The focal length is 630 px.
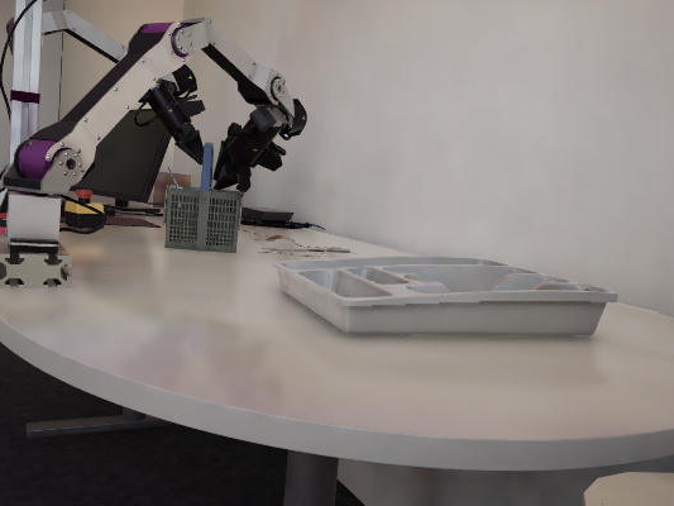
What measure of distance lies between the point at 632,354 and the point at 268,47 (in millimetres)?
2185

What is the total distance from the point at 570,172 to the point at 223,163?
0.675 metres

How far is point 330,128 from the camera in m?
2.071

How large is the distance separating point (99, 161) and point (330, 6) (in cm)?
98.1

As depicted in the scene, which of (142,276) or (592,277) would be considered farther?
(592,277)

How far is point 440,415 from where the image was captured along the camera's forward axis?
1.447ft

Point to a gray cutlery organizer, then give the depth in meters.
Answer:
(354, 301), 0.635 meters

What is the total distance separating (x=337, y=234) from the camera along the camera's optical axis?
6.590 feet

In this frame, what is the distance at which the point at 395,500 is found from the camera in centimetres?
168.0

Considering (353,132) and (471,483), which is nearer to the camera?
(471,483)

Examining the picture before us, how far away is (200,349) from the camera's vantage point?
54.6 cm

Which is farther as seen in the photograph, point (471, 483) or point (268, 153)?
point (471, 483)

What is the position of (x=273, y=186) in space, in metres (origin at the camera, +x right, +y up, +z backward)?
(-0.248, 0.260, -2.472)

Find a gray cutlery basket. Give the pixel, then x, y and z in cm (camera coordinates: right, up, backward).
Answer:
(216,210), at (-24.8, 8.7, -129.7)

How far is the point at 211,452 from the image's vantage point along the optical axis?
2051 mm

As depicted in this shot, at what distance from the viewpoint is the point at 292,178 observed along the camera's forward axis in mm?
2317

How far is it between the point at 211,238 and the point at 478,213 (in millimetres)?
596

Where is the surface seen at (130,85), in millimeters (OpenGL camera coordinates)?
(-284, 231, -866)

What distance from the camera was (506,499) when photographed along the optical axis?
1328mm
